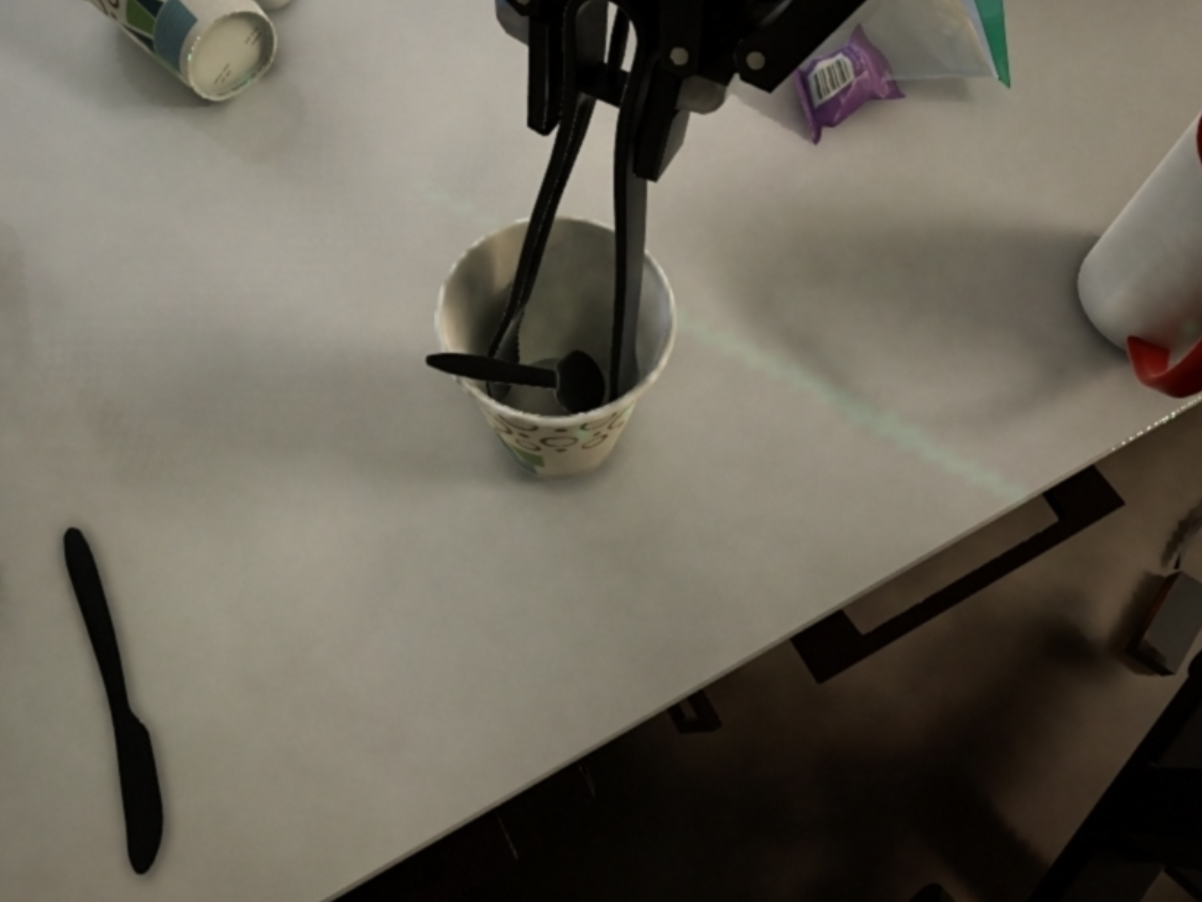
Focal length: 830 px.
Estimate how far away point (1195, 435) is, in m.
1.28
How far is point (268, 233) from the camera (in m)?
0.46
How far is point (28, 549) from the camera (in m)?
0.40
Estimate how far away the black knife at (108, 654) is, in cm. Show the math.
Real size ~ 15.2 cm
Edges: (83, 533), (153, 863)
Size in the image = sqrt((153 - 83)**2 + (863 - 533)**2) = 337 px
Distance from the camera = focal length * real size / size in the image = 830 * 15.2 / 337 = 37.4 cm
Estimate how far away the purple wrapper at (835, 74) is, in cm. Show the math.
Real size ~ 3.5 cm
Edges: (825, 55), (854, 110)
Size in the image = sqrt((854 - 825)**2 + (110 - 55)**2) = 62 px
Distance from the camera = focal length * real size / size in the image = 830 * 3.5 / 62 = 46.9 cm
